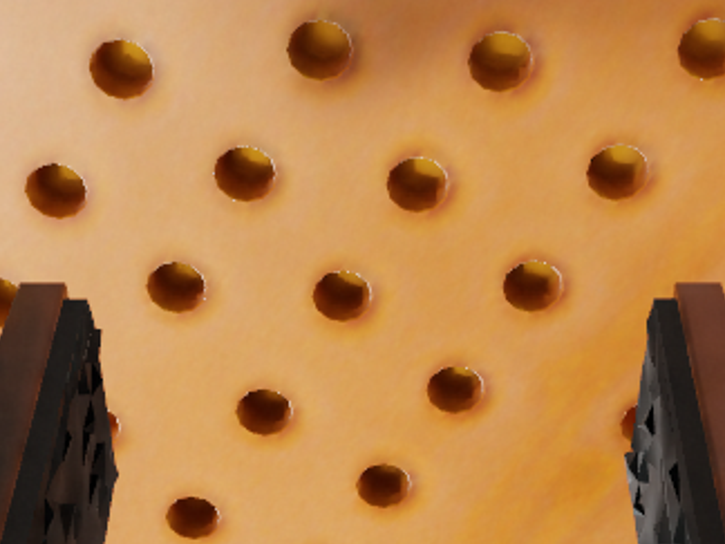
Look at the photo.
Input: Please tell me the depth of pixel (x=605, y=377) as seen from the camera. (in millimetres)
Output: Somewhere near 209 millimetres.
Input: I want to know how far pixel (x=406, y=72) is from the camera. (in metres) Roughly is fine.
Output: 0.19 metres, roughly.
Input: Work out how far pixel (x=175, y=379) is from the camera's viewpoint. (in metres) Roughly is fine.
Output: I'd say 0.21 metres.
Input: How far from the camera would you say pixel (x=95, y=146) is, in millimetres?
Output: Maybe 194 millimetres.
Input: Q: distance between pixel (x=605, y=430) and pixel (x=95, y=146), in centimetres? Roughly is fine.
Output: Roughly 8 centimetres in a straight line.
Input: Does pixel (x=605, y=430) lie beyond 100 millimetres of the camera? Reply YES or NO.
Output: YES
